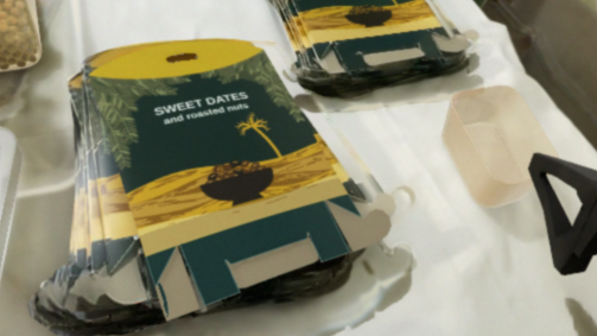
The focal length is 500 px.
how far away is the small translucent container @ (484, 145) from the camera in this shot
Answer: 482 millimeters
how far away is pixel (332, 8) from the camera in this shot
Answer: 528 millimeters
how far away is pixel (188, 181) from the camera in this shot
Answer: 352 millimeters
